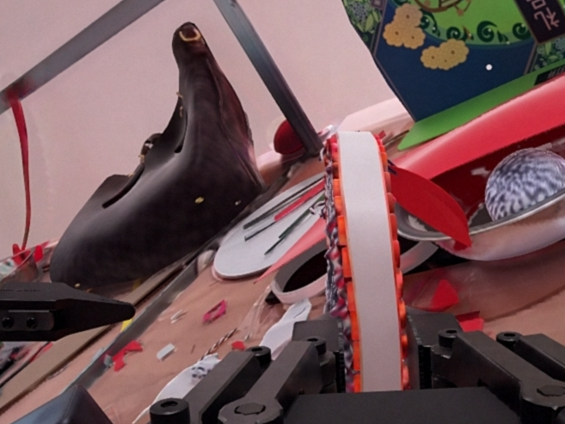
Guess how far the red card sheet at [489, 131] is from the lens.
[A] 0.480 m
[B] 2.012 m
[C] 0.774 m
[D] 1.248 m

A

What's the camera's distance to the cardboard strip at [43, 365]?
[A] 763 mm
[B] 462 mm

A

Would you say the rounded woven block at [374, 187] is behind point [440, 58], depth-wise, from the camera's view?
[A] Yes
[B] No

B

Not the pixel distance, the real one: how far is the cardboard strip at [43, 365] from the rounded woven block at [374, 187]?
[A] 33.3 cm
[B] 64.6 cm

B

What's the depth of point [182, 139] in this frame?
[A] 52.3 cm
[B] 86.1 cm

B

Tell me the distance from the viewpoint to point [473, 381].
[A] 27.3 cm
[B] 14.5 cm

B

